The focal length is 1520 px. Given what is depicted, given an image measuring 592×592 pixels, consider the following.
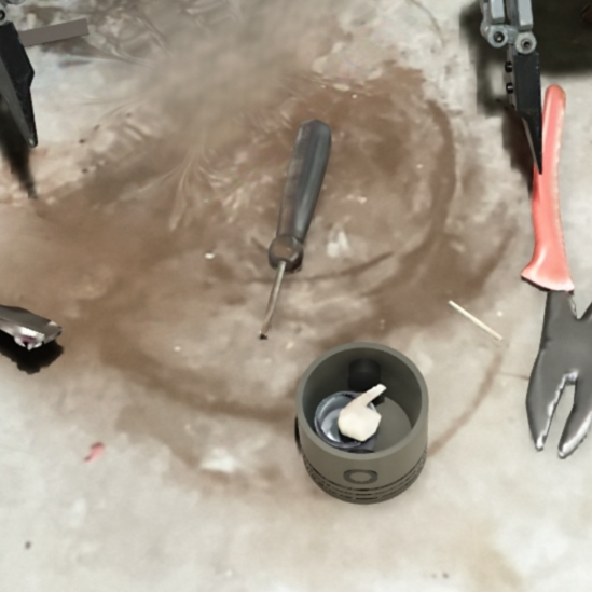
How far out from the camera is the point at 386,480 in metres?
0.703

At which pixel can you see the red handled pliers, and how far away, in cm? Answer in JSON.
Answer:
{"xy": [583, 348], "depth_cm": 74.5}

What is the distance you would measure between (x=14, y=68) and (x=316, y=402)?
0.689 ft

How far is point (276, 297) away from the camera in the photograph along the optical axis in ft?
2.546

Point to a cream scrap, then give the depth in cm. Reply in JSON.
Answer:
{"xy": [358, 424], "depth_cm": 70.4}

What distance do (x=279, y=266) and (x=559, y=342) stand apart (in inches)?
5.82

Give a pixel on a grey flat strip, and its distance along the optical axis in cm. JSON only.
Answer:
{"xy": [63, 33], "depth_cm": 89.1}

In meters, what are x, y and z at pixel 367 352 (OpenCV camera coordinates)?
(0.033, 0.026, 0.714)

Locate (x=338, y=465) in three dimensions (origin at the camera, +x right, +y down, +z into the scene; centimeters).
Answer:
(1.9, 7.7, 69.1)

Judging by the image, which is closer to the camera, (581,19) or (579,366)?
(579,366)

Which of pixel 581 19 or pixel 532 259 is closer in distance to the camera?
pixel 532 259

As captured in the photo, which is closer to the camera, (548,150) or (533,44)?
(533,44)

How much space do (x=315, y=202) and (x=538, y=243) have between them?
0.119 m

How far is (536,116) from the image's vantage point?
711mm

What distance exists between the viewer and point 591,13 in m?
0.870

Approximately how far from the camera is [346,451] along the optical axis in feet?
2.335

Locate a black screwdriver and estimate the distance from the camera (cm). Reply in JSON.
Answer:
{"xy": [297, 219], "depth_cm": 79.1}

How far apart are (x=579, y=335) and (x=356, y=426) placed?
128 mm

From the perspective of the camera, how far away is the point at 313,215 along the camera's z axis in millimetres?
803

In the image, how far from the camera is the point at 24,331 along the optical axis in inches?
28.52

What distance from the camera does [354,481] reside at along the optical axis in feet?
2.297
